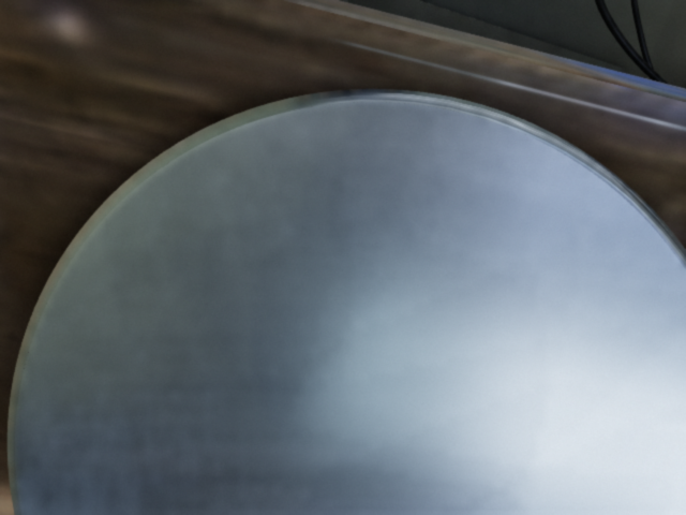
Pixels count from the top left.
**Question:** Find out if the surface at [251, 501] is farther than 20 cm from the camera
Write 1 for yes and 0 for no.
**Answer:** 0

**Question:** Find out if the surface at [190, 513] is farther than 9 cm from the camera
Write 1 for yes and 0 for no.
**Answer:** 0

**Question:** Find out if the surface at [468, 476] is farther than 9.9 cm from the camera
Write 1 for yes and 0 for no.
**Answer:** 0

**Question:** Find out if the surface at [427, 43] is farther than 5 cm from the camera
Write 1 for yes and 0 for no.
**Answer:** 1

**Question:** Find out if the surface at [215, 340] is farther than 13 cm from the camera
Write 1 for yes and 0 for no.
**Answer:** 0

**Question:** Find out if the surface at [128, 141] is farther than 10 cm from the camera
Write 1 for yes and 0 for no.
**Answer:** 0

